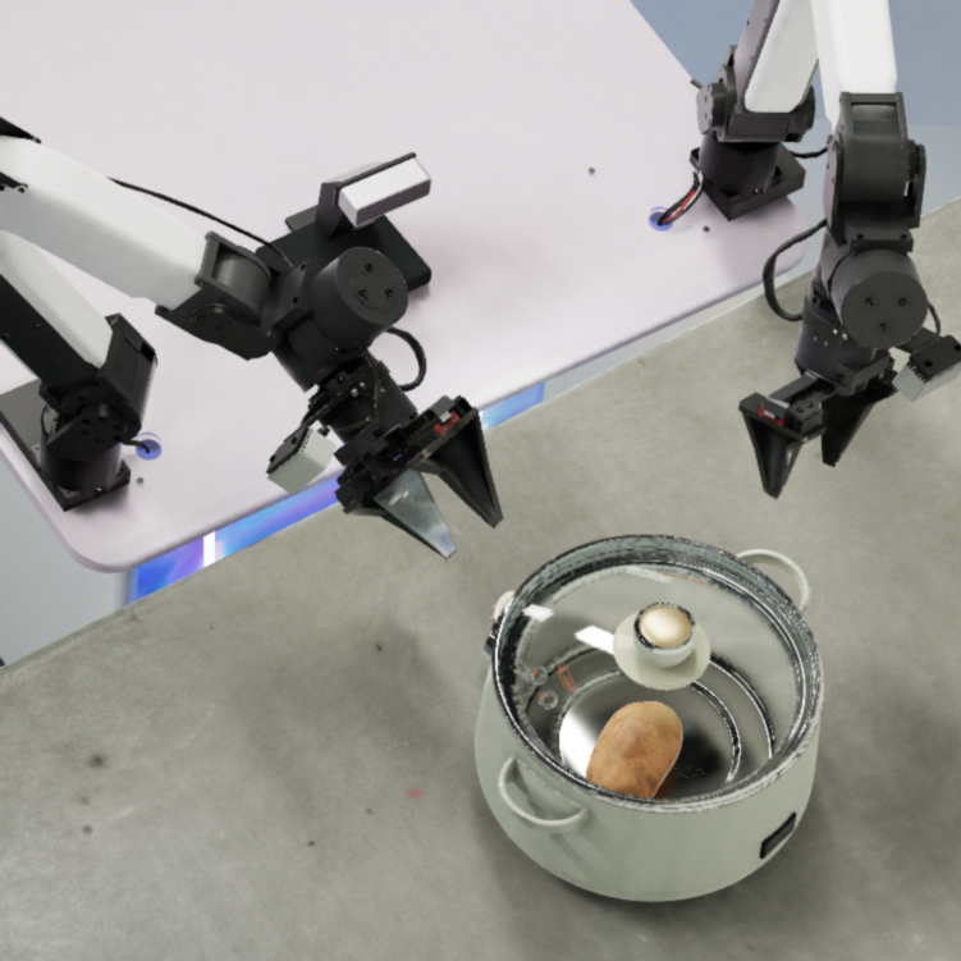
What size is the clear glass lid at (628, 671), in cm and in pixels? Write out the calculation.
Actual size ≈ 23.7 cm
Opposite edges: (492, 671), (822, 671)
Size in pixels = 822 - 492 = 330 px
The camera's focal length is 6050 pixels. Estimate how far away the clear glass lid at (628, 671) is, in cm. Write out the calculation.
Depth = focal length * actual size / size in pixels = 6050 * 23.7 / 330 = 434.5 cm
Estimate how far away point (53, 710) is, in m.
4.398
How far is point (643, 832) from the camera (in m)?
4.269
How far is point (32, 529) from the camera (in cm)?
494.1
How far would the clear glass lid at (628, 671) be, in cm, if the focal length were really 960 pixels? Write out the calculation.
Depth = focal length * actual size / size in pixels = 960 * 23.7 / 330 = 68.9 cm
